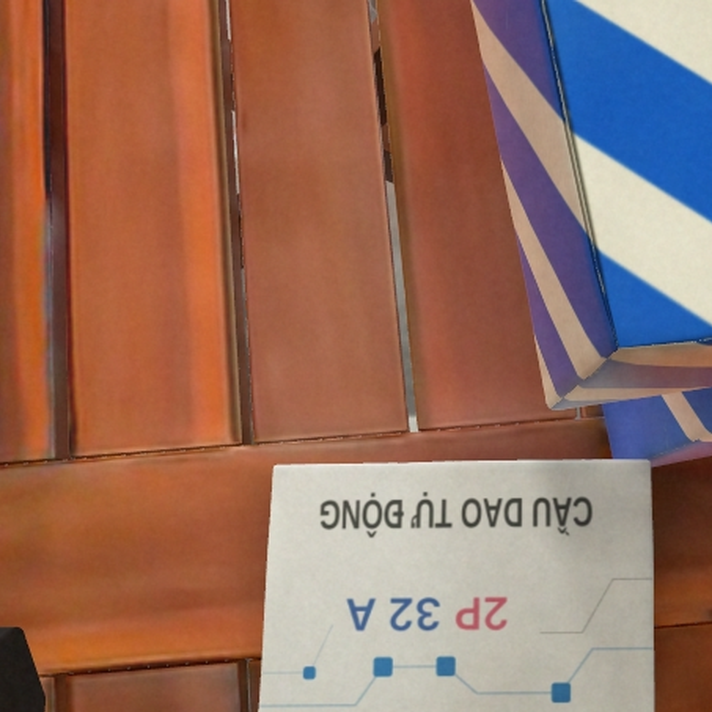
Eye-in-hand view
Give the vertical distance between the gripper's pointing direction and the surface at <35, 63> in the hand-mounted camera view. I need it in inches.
up 1.8 in
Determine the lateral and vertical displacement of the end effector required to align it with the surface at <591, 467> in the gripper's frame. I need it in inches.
right 1.3 in; down 0.6 in
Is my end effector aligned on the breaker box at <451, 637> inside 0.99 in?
no
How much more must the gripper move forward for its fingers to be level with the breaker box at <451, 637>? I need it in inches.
approximately 1.7 in
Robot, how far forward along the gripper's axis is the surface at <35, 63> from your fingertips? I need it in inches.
approximately 6.4 in
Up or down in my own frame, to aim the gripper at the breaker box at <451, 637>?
down
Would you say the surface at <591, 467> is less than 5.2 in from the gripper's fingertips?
yes
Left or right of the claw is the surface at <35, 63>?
left
